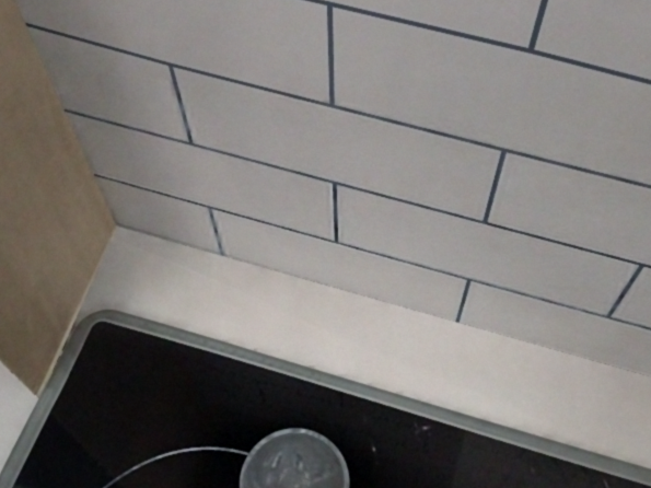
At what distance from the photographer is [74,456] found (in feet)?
0.973

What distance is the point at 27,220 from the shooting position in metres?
0.279

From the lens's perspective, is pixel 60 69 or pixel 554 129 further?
pixel 60 69

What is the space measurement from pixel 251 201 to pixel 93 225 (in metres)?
0.071

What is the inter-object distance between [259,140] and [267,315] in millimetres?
88

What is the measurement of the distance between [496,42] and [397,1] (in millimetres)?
25

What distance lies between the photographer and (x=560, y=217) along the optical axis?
24.6 cm

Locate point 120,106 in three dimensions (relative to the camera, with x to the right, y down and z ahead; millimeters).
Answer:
(-65, -44, 274)

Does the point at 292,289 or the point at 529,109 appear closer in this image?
the point at 529,109

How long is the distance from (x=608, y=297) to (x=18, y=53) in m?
0.199

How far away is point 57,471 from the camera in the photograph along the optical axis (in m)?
0.294

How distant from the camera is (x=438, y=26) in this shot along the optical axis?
20.0 cm

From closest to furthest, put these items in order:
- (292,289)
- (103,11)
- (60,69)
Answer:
(103,11) → (60,69) → (292,289)

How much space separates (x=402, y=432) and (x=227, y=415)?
0.211 ft

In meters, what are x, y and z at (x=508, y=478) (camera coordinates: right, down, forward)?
(0.065, 0.083, 0.288)

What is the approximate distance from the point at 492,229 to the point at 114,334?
0.495 feet

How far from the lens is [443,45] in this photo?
0.669 feet

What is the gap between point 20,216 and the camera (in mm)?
274

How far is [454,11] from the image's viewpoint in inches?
7.64

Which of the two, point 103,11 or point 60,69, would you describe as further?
point 60,69

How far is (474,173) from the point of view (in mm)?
242

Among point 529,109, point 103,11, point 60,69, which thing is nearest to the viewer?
point 529,109

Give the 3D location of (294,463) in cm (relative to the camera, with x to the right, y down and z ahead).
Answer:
(-1.1, 7.7, 28.8)
